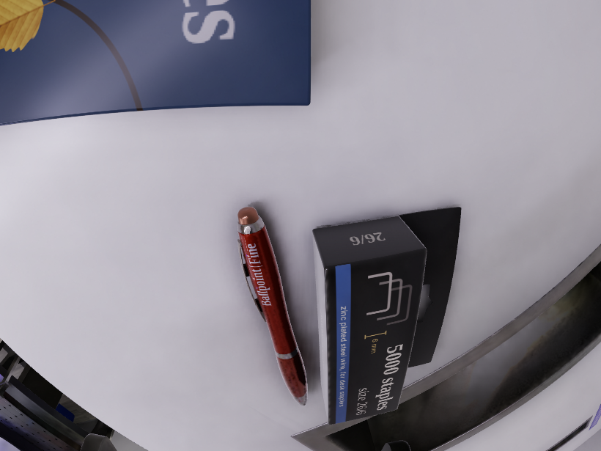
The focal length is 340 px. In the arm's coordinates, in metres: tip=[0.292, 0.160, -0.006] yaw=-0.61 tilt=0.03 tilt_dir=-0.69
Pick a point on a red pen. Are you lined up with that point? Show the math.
Red pen: at (265, 260)
Spot straight below the gripper: (247, 305)
Gap right in the image ≈ 0.009 m
Gap up in the image ≈ 0.034 m
Image right, in the arm's axes = (cos(yaw), sin(yaw)) = (cos(-0.61), sin(-0.61)) = (0.820, -0.573)
Image up, in the arm's axes = (-sin(yaw), cos(yaw)) = (0.573, 0.820)
Move = gap right × image right + gap up × image up = 0.009 × (0.820, -0.573) + 0.034 × (0.573, 0.820) = (0.027, 0.023) m
New position = tip + move = (0.292, 0.160) + (0.027, 0.023) = (0.319, 0.183) m
Distance to move = √(0.027² + 0.023²) = 0.035 m
Lined up (within 0.02 m)? 0.035 ≥ 0.02, so no
